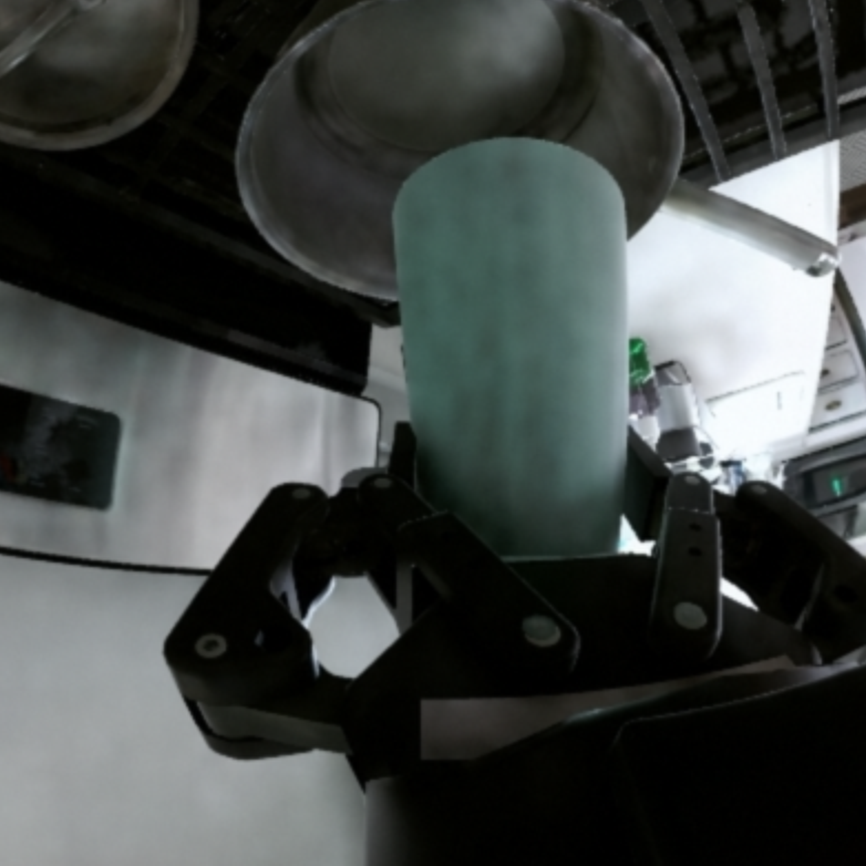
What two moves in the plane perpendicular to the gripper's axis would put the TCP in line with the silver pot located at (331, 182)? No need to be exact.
8 cm to the left / 10 cm up

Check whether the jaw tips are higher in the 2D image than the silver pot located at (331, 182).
no

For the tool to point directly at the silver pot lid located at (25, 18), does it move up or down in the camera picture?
up

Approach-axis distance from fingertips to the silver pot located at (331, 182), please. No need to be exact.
14 cm

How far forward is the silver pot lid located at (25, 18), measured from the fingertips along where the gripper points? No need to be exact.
5 cm

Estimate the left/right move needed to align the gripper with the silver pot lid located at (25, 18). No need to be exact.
23 cm to the left

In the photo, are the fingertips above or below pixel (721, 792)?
above

